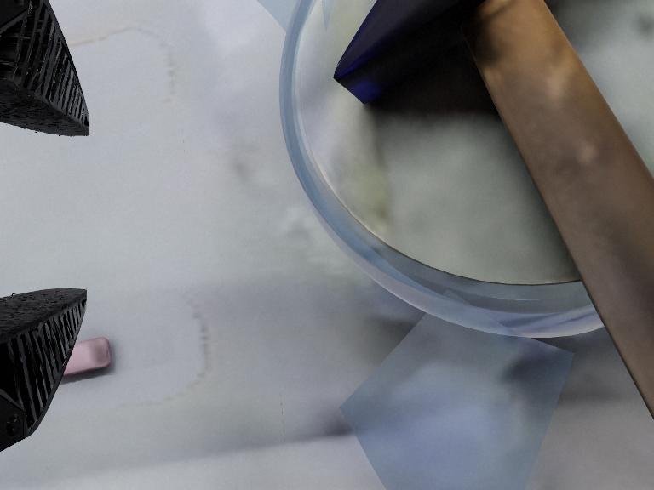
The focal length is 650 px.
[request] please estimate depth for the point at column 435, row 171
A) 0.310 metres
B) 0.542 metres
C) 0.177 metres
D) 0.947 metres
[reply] C
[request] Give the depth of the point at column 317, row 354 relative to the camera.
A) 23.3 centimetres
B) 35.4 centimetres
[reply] A
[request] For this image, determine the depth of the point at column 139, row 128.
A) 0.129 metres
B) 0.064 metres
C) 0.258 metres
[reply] C
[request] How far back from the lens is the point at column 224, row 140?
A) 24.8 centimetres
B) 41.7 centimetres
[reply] A
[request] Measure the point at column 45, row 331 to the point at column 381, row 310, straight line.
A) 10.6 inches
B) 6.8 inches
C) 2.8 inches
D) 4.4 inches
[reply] D
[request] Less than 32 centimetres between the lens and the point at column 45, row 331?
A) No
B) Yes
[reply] B
